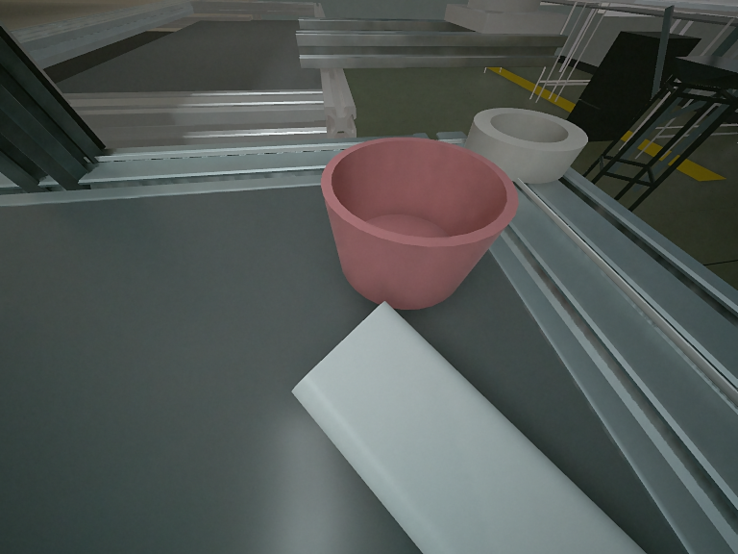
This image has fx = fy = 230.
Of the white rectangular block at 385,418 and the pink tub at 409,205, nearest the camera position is the white rectangular block.
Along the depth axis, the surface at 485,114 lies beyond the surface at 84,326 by 72 millimetres.
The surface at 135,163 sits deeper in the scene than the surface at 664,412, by 72 millimetres.
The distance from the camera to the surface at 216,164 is 138 millimetres.
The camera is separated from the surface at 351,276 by 80 millimetres.
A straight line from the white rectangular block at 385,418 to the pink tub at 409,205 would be 92 millimetres long.
